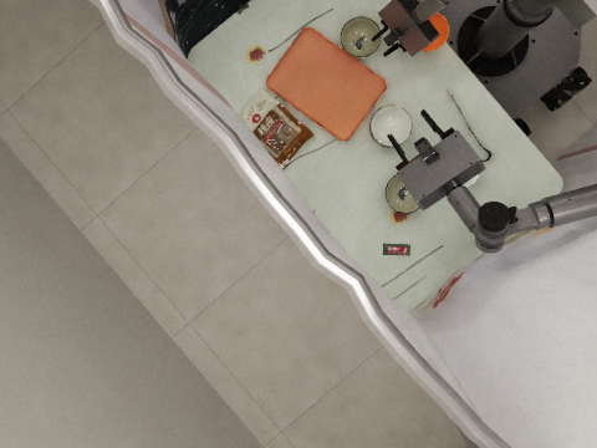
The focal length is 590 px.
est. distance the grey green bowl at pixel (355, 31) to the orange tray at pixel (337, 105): 0.21m
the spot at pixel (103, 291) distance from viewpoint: 2.24m
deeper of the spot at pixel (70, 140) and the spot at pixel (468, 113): the spot at pixel (70, 140)
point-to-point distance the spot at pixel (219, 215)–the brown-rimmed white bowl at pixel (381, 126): 1.01m
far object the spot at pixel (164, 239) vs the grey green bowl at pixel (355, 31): the spot at pixel (164, 239)
